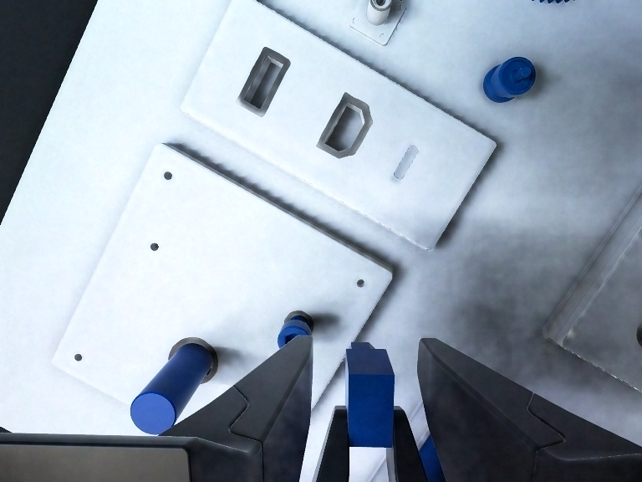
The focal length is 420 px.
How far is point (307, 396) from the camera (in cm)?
9.1
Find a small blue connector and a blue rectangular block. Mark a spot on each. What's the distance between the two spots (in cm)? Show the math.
Small blue connector: pixel (523, 78), depth ≈ 15.5 cm
Blue rectangular block: pixel (364, 376), depth ≈ 10.9 cm
Offset in the image plane ≈ 11.5 cm
Depth offset = 15.5 − 10.9 = 4.6 cm
Total distance = √(offset in the image plane² + depth offset²) = √(11.5² + 4.6²) = 12.4 cm
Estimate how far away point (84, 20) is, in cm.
17.5
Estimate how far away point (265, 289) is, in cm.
17.5
